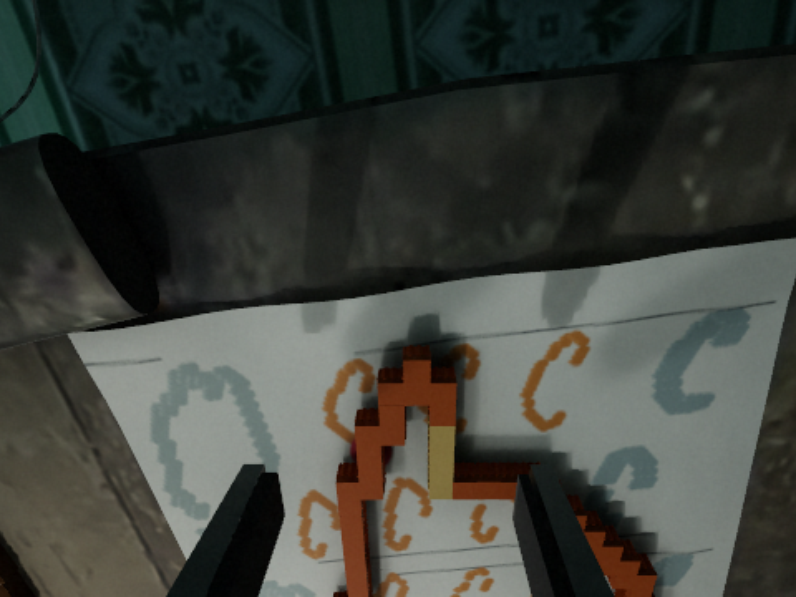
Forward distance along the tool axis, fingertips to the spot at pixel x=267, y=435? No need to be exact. 3 cm.
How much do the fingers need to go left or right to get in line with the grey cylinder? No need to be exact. Left by 7 cm.
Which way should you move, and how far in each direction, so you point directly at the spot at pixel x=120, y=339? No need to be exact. Left by 7 cm and up by 2 cm.
